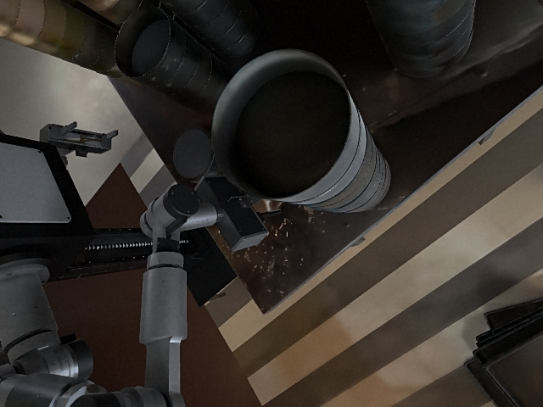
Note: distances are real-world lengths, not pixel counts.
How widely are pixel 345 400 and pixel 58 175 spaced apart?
1423 mm

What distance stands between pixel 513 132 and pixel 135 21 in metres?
1.316

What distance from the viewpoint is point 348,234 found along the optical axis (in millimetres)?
743

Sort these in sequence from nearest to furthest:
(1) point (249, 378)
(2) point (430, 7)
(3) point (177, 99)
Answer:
1. (2) point (430, 7)
2. (3) point (177, 99)
3. (1) point (249, 378)

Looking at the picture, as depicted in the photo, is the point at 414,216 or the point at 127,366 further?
the point at 127,366

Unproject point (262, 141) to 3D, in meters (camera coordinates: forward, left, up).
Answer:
(0.388, 0.010, 0.073)

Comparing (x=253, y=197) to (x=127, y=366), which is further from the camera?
(x=127, y=366)

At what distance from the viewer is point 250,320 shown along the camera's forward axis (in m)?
1.696

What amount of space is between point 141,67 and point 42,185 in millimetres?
345

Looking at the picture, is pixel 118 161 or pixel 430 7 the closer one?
pixel 430 7

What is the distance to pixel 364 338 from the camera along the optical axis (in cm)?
143.5

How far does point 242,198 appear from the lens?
691 mm

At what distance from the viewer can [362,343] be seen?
56.58 inches

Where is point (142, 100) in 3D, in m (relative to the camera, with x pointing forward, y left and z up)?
(1.072, 0.420, 0.335)

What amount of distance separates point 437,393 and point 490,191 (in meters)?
0.818

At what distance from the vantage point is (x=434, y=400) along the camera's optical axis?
1300 millimetres

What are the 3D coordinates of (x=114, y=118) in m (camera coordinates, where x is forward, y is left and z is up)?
(2.268, 1.076, 0.586)

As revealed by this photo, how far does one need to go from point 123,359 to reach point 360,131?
2301mm

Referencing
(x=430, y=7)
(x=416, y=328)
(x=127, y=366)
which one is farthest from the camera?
(x=127, y=366)

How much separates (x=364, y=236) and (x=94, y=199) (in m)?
1.871

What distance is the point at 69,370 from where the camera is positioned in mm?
573

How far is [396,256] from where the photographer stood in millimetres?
1394

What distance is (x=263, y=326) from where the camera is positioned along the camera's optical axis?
1.661m
